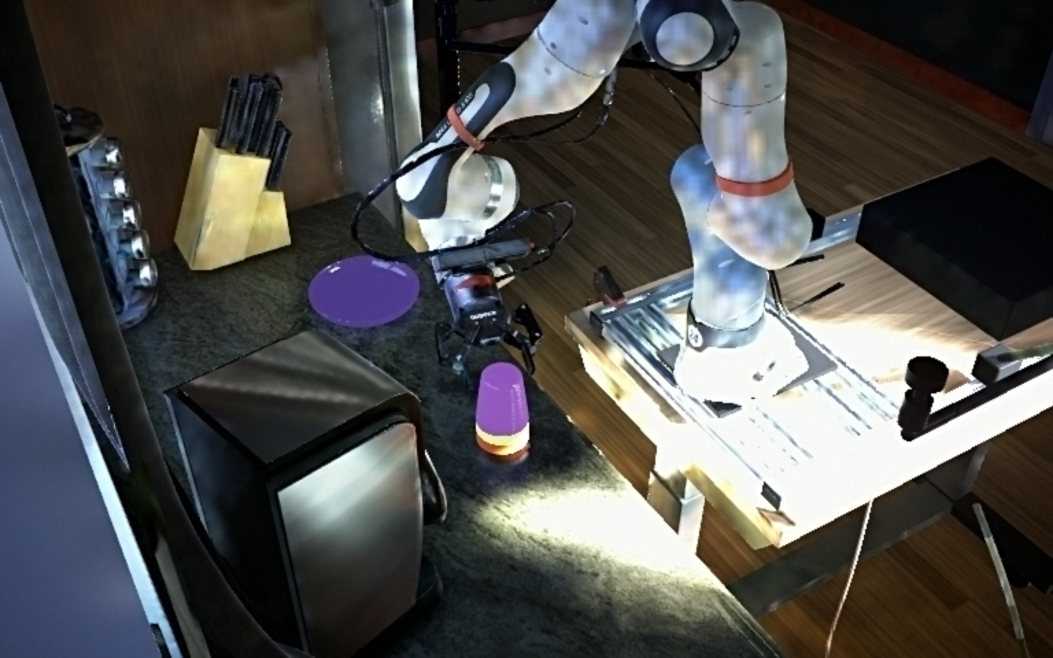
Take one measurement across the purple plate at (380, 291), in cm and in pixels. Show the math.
Physical span ~ 18.5 cm
Edge pixels: (308, 291), (419, 291)
Apparent span = 419 - 308 = 111 px
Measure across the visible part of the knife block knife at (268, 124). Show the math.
Physical span ~ 12.2 cm
Edge pixels: (260, 157), (278, 89)
Apparent span = sqrt((278 - 260)**2 + (157 - 89)**2) = 70 px
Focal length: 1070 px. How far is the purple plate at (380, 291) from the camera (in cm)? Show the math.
Distance from the camera = focal length * physical span / apparent span = 1070 * 18.5 / 111 = 178.3 cm
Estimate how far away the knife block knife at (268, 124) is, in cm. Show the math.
Distance from the camera = focal length * physical span / apparent span = 1070 * 12.2 / 70 = 186.5 cm
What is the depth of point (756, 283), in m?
1.59
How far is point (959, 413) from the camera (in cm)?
112.8
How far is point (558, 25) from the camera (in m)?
1.34
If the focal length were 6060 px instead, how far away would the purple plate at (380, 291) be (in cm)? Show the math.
Distance from the camera = focal length * physical span / apparent span = 6060 * 18.5 / 111 = 1010.0 cm
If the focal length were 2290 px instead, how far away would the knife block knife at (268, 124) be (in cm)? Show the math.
Distance from the camera = focal length * physical span / apparent span = 2290 * 12.2 / 70 = 399.1 cm
